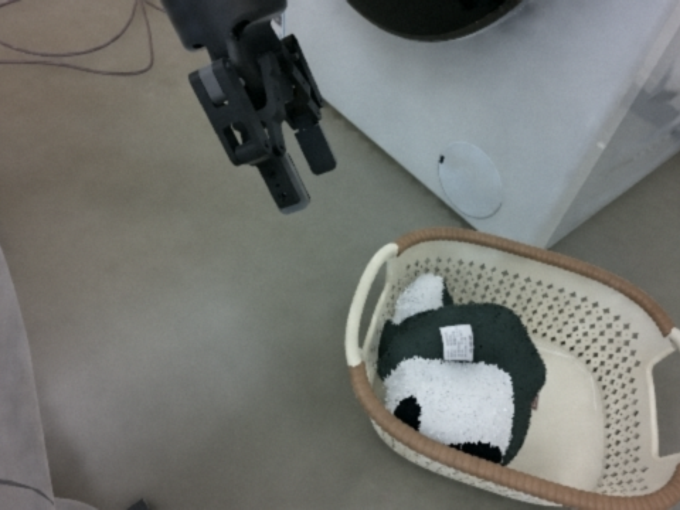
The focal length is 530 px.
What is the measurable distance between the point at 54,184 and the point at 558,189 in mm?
596

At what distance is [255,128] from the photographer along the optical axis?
314 mm

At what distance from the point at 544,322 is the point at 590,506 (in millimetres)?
225

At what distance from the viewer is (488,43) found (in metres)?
0.521

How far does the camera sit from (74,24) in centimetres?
90.0

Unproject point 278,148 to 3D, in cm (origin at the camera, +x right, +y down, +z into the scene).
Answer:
(-3.9, -6.7, 33.4)

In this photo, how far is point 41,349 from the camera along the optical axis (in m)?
0.536

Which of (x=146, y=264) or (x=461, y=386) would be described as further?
(x=146, y=264)

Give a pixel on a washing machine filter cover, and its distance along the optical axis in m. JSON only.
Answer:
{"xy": [465, 163], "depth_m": 0.623}

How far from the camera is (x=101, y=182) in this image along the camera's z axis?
2.241ft

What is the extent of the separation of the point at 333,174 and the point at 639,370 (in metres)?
0.440

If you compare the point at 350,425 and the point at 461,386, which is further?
the point at 350,425

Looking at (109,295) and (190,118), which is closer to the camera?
(109,295)

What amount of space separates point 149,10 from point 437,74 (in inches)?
24.23

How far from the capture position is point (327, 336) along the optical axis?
1.873ft

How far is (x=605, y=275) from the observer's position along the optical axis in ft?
1.646

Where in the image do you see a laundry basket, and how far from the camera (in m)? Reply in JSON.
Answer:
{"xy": [565, 429], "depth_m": 0.519}

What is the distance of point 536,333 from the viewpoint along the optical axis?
22.51 inches

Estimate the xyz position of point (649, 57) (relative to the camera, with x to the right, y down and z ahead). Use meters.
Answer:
(0.255, -0.163, 0.421)
